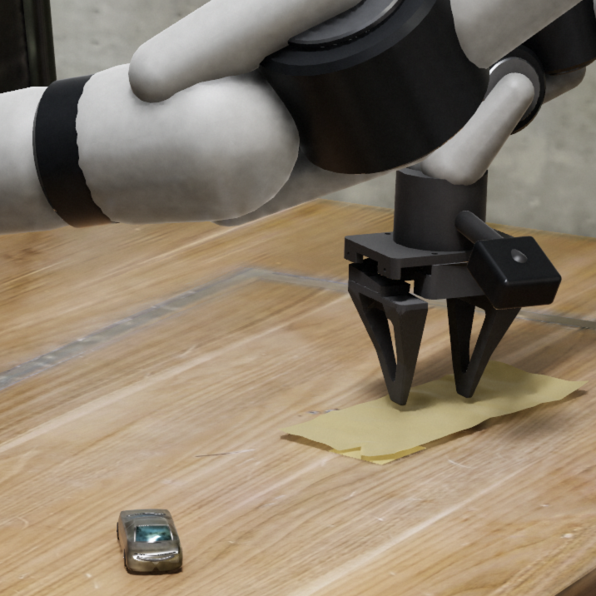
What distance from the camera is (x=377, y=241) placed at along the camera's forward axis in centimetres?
200.3

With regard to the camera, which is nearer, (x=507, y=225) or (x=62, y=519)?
(x=62, y=519)

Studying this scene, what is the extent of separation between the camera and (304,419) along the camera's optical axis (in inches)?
79.59

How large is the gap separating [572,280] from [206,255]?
272mm

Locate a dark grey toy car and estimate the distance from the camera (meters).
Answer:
(148, 546), 1.751 meters

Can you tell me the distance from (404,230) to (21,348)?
0.315 m

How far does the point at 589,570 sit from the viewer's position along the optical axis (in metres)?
1.764

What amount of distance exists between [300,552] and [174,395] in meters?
0.303

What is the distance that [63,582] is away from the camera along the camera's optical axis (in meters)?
1.736

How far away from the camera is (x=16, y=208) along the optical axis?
1372mm

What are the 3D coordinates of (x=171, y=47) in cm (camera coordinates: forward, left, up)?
(132.5, 5.2, 10.2)

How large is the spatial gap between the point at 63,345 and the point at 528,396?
32.6cm

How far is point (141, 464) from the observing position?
193.3 cm

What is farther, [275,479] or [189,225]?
[189,225]

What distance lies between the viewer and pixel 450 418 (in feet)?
6.597

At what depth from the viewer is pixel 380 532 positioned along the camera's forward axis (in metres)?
1.818

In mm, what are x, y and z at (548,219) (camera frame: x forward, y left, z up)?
(2493, -192, 60)

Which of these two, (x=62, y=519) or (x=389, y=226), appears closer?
(x=62, y=519)
